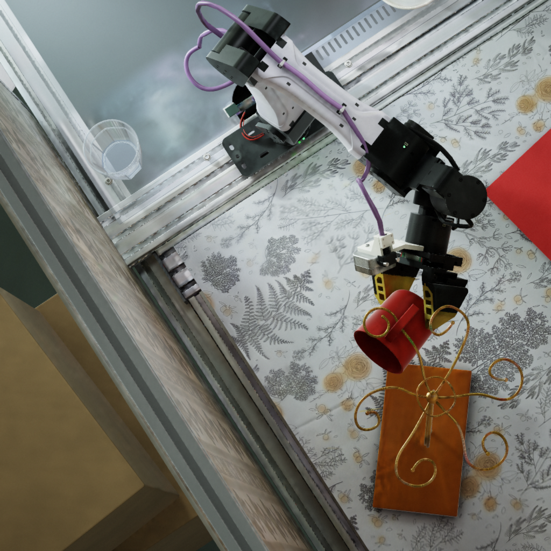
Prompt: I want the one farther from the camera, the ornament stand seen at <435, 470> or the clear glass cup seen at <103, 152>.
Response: The clear glass cup.

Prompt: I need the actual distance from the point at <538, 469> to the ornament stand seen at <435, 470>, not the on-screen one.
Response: 0.40 metres.

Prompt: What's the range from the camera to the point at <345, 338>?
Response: 2.79 metres.

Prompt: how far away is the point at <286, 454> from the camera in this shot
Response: 2.82 metres.

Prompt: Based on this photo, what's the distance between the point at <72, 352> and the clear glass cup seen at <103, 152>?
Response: 0.45 metres.

